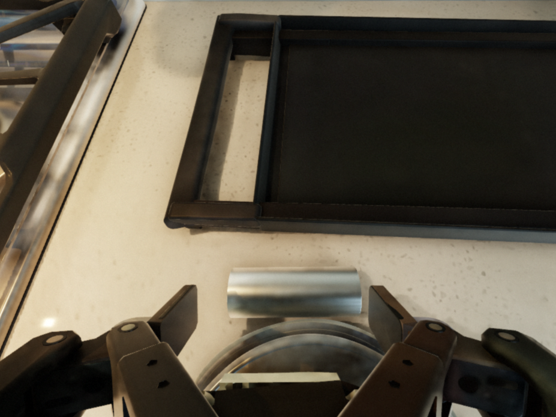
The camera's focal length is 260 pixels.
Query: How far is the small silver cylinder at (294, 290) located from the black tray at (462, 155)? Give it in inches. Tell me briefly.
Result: Close to 6.8 in.
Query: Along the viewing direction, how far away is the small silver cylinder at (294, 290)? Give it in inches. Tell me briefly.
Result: Somewhere near 6.1 in.
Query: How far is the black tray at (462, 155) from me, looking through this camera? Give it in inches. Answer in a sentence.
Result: The camera is 8.0 in from the black tray at (462, 155).
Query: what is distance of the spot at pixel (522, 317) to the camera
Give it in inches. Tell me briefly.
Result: Close to 6.7 in.
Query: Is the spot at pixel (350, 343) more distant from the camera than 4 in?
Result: Yes
